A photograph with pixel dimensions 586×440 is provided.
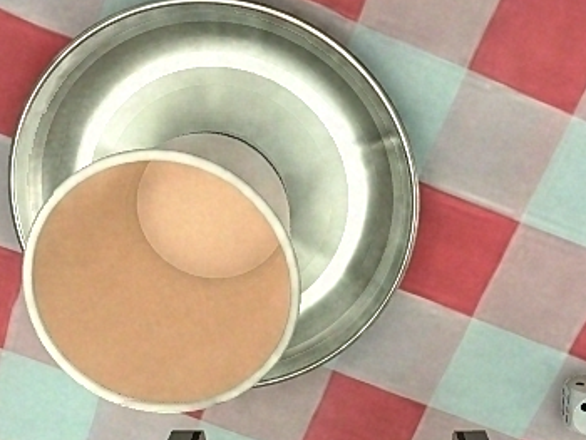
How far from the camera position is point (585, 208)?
0.283m

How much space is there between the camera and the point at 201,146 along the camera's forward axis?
22.9cm

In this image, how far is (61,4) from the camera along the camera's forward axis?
0.910ft

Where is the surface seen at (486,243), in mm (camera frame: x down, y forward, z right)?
(9, 288, 70)

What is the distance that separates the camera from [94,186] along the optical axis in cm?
22.7

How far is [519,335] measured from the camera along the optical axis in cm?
29.8

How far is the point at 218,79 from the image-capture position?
27.8cm

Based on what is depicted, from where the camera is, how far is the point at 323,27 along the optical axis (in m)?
0.272

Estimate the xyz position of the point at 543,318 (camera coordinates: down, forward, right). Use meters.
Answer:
(0.037, 0.295, 0.094)

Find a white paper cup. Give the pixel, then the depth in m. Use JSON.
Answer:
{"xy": [190, 315], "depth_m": 0.263}

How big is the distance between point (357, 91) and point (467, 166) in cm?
4.8

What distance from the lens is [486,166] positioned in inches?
11.09
